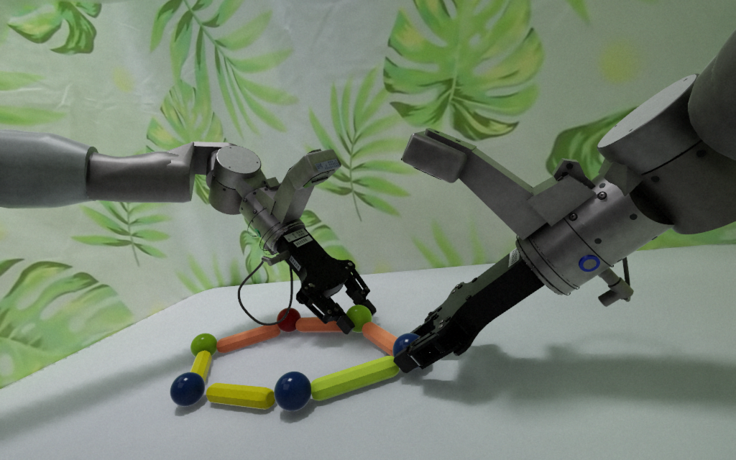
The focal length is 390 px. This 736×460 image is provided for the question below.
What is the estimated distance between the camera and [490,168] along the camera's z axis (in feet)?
0.943

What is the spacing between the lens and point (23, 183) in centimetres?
44.3

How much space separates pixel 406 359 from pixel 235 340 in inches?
10.89

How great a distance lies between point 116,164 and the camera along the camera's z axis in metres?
0.484

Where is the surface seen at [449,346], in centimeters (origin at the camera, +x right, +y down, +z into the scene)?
(6.8, 9.6, 32.2)

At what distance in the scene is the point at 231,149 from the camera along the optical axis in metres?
0.539

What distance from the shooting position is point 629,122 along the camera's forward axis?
25.9 cm

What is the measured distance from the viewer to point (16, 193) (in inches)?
17.55

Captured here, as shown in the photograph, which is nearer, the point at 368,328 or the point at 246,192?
the point at 368,328

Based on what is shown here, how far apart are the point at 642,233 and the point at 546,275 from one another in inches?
2.57

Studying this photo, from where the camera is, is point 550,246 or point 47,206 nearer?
point 550,246

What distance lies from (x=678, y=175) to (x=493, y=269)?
0.143 metres

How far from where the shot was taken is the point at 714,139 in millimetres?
191

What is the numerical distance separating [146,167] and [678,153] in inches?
21.06

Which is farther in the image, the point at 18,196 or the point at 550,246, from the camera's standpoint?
the point at 18,196

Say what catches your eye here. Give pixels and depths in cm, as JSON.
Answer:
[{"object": "lime green stick", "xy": [366, 370], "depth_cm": 36.1}, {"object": "green ball", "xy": [208, 342], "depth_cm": 51.2}, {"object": "yellow stick", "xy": [228, 391], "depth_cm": 38.5}, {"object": "orange stick", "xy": [241, 337], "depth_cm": 52.5}, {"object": "blue ball", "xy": [291, 394], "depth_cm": 34.0}]

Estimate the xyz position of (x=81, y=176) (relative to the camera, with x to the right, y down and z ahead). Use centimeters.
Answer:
(-34.3, -6.4, 46.4)

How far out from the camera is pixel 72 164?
1.507 feet
